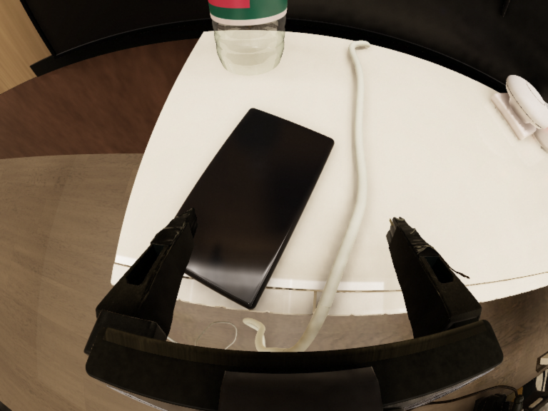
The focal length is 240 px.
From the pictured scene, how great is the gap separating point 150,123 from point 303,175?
1.780 ft

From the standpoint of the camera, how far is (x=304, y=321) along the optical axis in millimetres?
523

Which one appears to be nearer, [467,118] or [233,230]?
[233,230]

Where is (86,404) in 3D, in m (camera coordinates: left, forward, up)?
(0.560, 0.383, -0.596)

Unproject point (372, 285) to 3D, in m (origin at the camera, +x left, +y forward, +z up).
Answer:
(-0.066, 0.147, -0.054)

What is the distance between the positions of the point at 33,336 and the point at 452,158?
1132mm

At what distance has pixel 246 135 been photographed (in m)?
0.178

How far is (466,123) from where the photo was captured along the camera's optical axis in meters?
0.209

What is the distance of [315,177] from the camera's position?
166 millimetres

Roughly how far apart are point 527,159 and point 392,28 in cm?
27.0

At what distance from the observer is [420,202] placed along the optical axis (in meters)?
0.170

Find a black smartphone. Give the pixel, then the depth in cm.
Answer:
(252, 163), 16.8 cm

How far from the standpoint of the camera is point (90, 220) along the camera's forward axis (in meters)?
0.598

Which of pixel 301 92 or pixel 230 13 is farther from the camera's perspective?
pixel 301 92

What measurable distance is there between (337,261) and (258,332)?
16.0 cm

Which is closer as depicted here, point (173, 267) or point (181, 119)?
point (173, 267)

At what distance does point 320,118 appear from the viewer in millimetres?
196

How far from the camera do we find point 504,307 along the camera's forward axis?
50.9 cm
